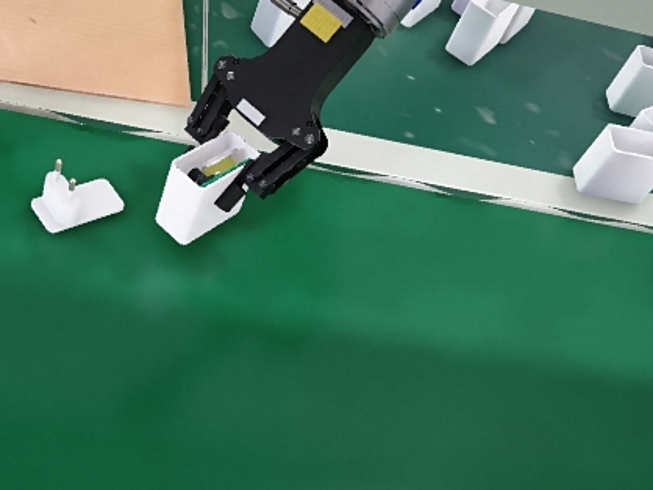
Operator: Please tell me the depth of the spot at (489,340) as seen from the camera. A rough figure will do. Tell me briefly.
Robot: Roughly 29 inches.
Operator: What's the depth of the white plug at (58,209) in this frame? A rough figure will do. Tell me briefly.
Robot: 26 inches, roughly.
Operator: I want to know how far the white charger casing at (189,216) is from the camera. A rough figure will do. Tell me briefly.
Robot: About 26 inches.
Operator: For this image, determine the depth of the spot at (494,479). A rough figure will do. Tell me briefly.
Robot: It's about 26 inches away.
